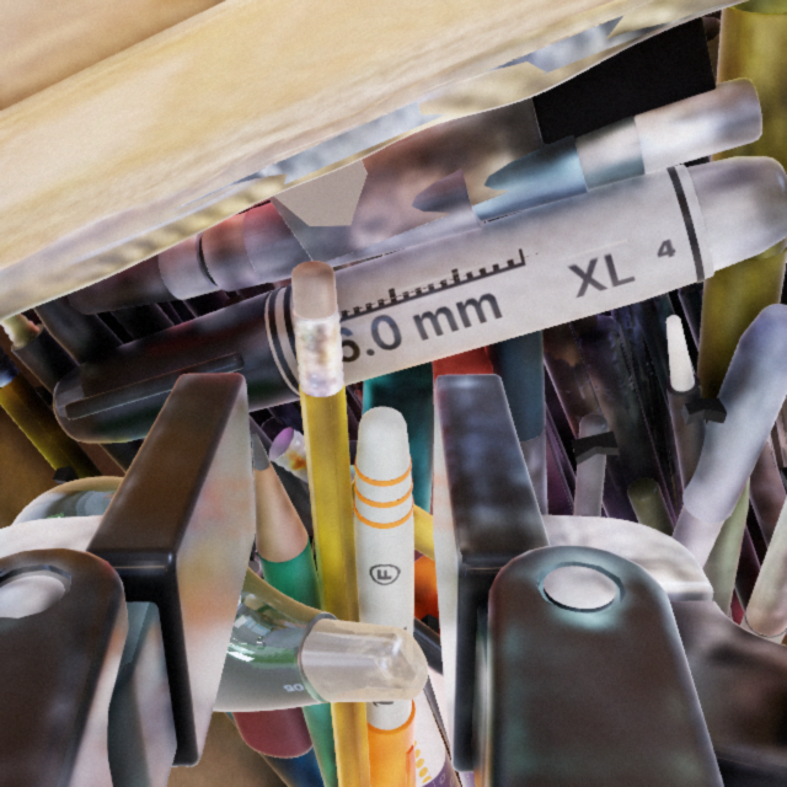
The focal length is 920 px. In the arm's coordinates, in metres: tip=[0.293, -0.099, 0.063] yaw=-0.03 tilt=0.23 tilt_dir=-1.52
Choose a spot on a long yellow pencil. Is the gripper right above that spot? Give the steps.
Long yellow pencil: pixel (327, 389)
Spot straight below the gripper: (352, 216)
Offset right in the picture ~ -0.003 m
Offset up in the picture ~ -0.018 m
Picture right, in the arm's axes = (cos(yaw), sin(yaw)) = (cos(-0.03), sin(-0.03)) = (1.000, -0.030)
Picture up, in the arm's axes = (-sin(yaw), cos(yaw)) = (0.030, 1.000)
Move = offset right * picture right + offset up * picture up = -0.003 * (1.000, -0.030) + (-0.018) * (0.030, 1.000) = (-0.004, -0.018) m
Goal = tip + move = (0.293, -0.099) + (-0.004, -0.018) = (0.289, -0.117) m
Length of the move = sqrt((-0.004)**2 + (-0.018)**2) = 0.018 m
Lined up (within 0.02 m)? 0.018 < 0.02, so yes
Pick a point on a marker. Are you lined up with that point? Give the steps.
Marker: pixel (386, 599)
Spot straight below the gripper: (352, 216)
Offset right in the picture ~ 0.005 m
Offset up in the picture ~ -0.065 m
Picture right, in the arm's axes = (cos(yaw), sin(yaw)) = (cos(-0.03), sin(-0.03)) = (1.000, -0.030)
Picture up, in the arm's axes = (-sin(yaw), cos(yaw)) = (0.030, 1.000)
Move = offset right * picture right + offset up * picture up = 0.005 * (1.000, -0.030) + (-0.065) * (0.030, 1.000) = (0.003, -0.065) m
Goal = tip + move = (0.293, -0.099) + (0.003, -0.065) = (0.296, -0.164) m
Length of the move = sqrt(0.003**2 + (-0.065)**2) = 0.065 m
Lined up (within 0.02 m)? 0.065 >= 0.02, so no
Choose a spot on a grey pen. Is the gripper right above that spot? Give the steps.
Grey pen: pixel (754, 399)
Spot straight below the gripper: (352, 216)
Offset right in the picture ~ 0.073 m
Offset up in the picture ~ -0.034 m
Picture right, in the arm's axes = (cos(yaw), sin(yaw)) = (cos(-0.03), sin(-0.03)) = (1.000, -0.030)
Picture up, in the arm's axes = (-sin(yaw), cos(yaw)) = (0.030, 1.000)
Move = offset right * picture right + offset up * picture up = 0.073 * (1.000, -0.030) + (-0.034) * (0.030, 1.000) = (0.072, -0.036) m
Goal = tip + move = (0.293, -0.099) + (0.072, -0.036) = (0.365, -0.135) m
Length of the move = sqrt(0.072**2 + (-0.036)**2) = 0.080 m
Lined up (within 0.02 m)? 0.080 >= 0.02, so no
